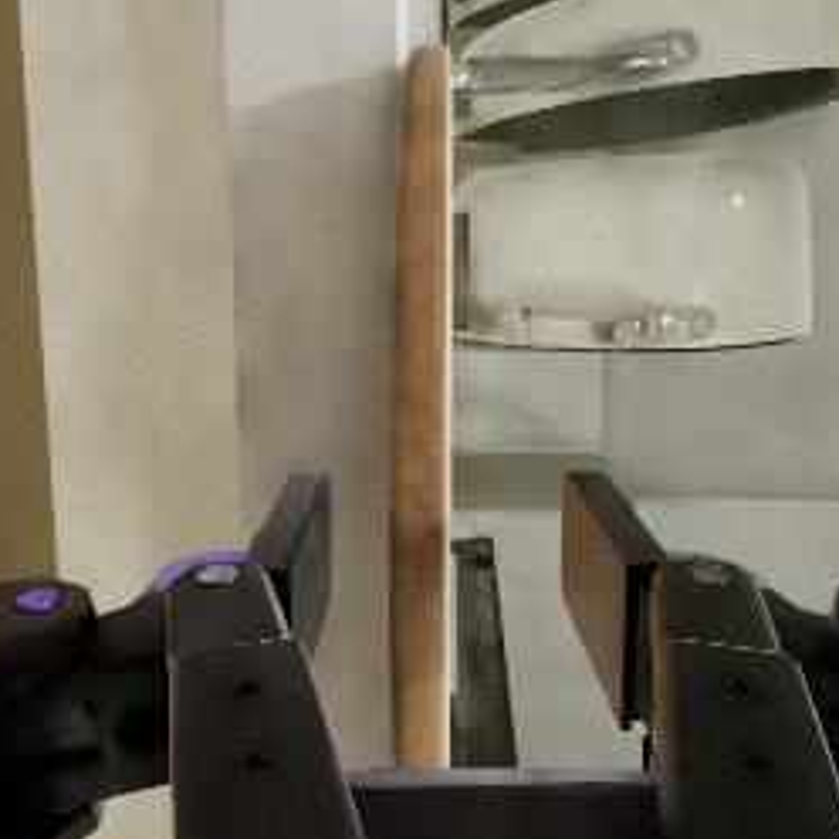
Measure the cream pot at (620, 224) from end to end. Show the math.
True size: about 22.0 cm
Endpoints: (470, 252), (807, 252)
Apparent size = 807 - 470 = 337 px
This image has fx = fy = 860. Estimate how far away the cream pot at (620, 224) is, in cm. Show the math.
Depth = focal length * true size / apparent size = 860 * 22.0 / 337 = 56.1 cm
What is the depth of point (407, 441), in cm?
12.6
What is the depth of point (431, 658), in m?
0.13
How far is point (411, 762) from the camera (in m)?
0.14
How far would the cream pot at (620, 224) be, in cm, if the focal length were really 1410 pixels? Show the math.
Depth = focal length * true size / apparent size = 1410 * 22.0 / 337 = 92.0 cm
